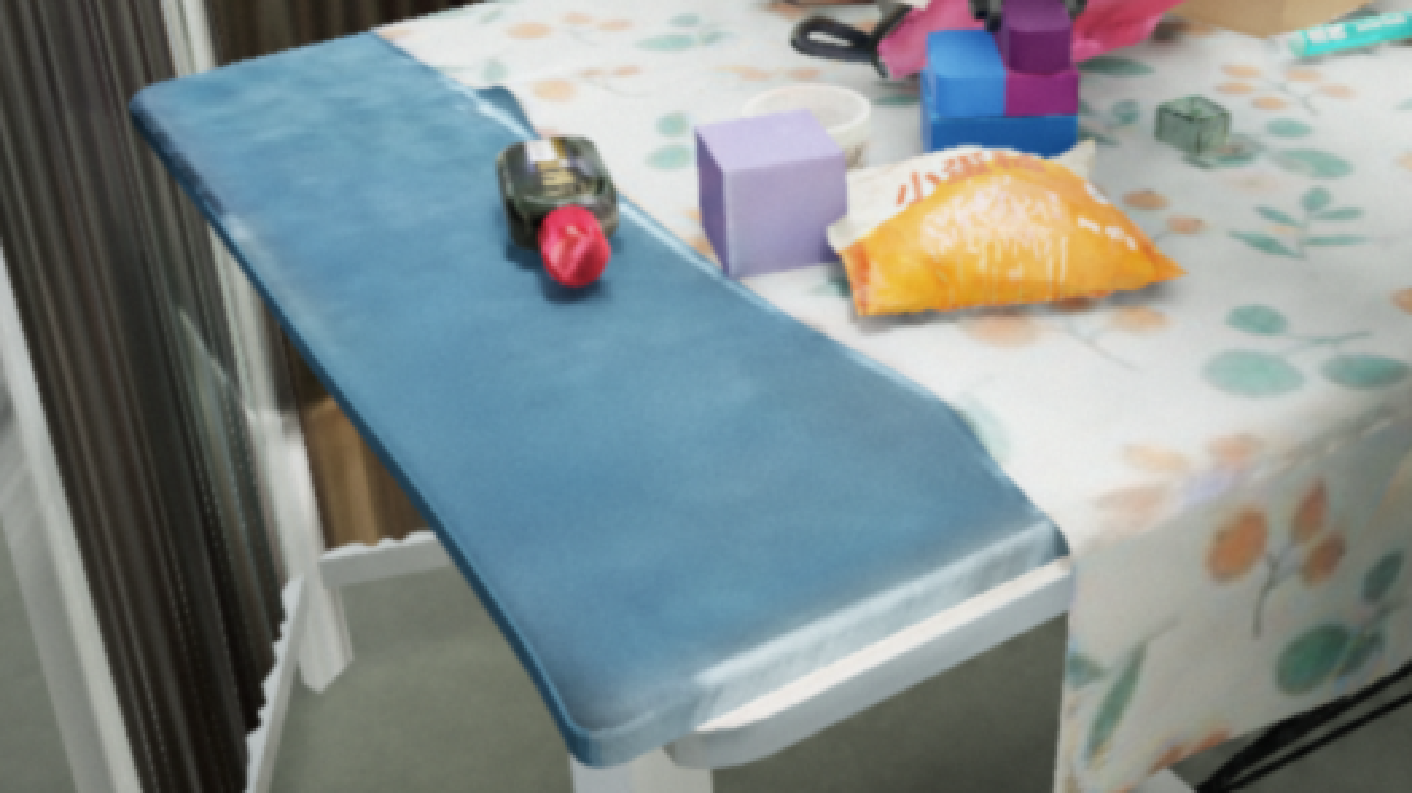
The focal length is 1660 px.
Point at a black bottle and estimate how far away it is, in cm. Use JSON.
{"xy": [568, 168], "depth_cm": 74.1}
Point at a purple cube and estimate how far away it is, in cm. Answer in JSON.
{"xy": [757, 221], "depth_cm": 68.6}
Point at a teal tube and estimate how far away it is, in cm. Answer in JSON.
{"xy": [1343, 41], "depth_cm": 84.4}
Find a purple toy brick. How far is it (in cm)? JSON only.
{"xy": [1028, 63], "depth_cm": 71.8}
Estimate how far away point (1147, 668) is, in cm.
57.3
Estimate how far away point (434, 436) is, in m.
0.610
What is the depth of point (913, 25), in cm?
85.5
